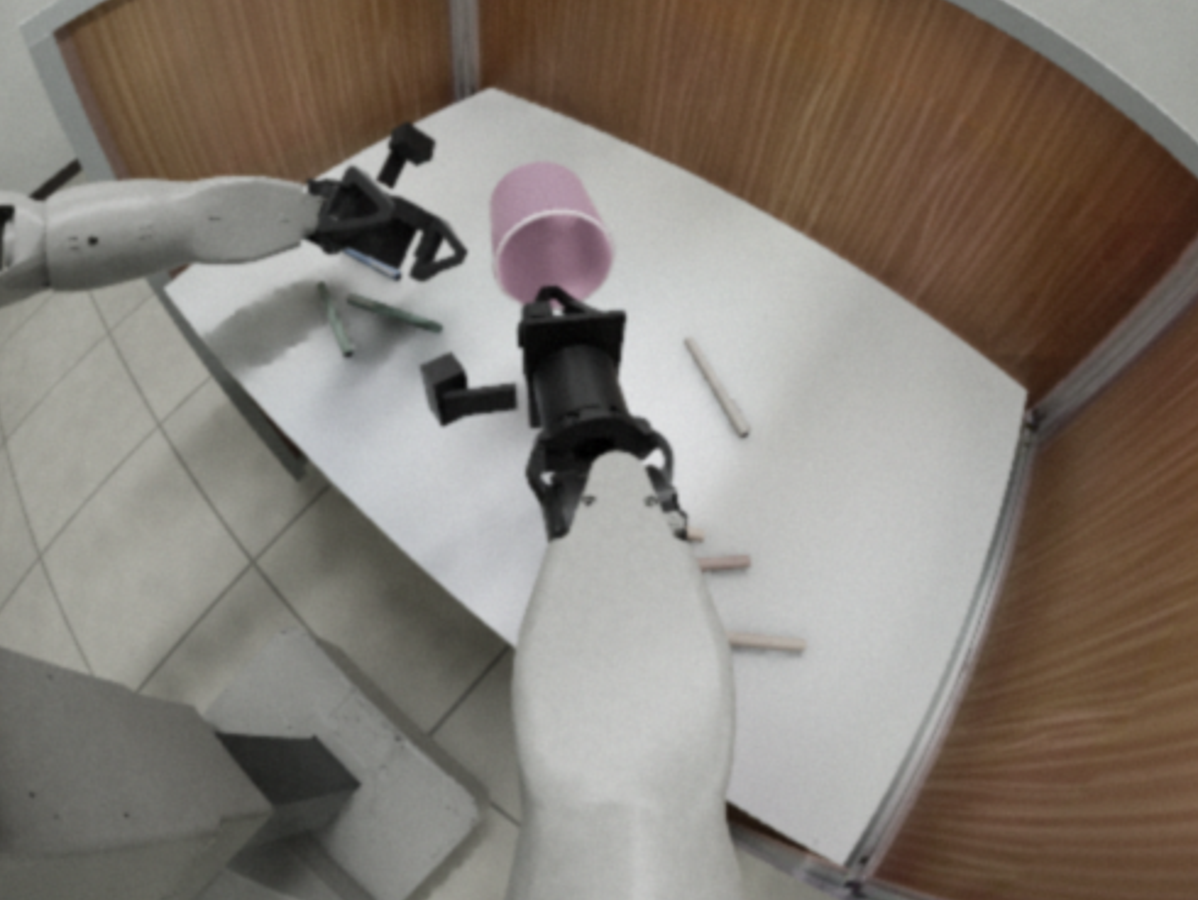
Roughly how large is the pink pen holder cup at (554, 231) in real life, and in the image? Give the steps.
Actual size ≈ 8.3 cm
Opposite edges: (491, 236), (605, 227)
Size in the image = √((605 − 491)² + (236 − 227)²) = 114 px
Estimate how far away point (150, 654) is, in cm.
98.7
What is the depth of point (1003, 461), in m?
0.62
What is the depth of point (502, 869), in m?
0.90
